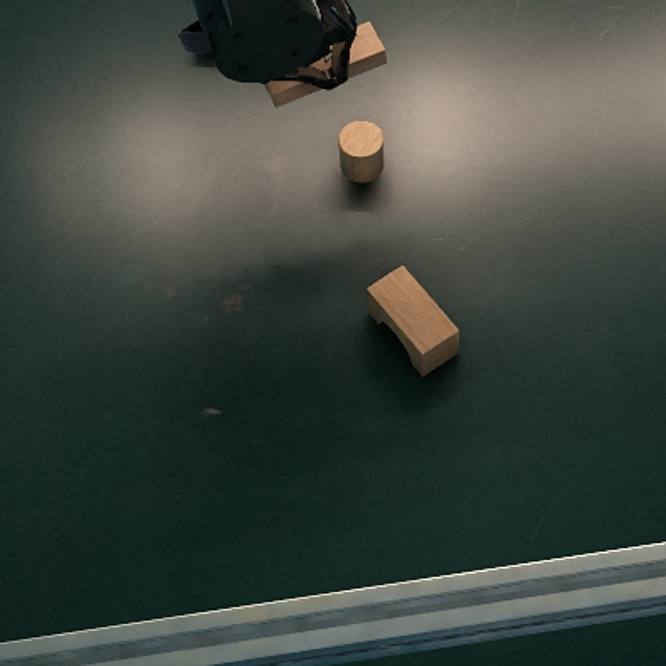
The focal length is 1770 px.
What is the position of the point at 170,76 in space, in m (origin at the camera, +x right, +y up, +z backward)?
(-0.111, 0.176, -1.211)

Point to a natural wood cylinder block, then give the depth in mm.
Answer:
(369, 150), 1138 mm

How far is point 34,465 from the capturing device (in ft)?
3.530

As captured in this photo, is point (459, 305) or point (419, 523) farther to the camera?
point (459, 305)

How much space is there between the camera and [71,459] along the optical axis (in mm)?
1076

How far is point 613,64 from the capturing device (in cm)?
119.9

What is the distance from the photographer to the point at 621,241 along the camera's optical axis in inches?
44.54

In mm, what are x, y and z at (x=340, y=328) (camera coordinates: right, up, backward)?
(5, 3, -1111)

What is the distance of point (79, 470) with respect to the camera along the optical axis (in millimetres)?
1073

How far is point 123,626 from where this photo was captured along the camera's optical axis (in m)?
0.923

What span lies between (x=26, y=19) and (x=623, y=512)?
0.543m

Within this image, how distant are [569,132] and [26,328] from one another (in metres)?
0.379

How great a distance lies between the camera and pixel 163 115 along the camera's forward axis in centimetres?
119.6

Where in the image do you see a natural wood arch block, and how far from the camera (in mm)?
[404, 311], 1080 mm

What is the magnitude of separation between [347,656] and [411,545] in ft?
0.408

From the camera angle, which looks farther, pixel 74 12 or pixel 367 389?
pixel 74 12

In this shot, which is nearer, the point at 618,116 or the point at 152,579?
the point at 152,579

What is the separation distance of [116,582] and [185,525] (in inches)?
2.06

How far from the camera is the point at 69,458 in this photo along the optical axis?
1077mm
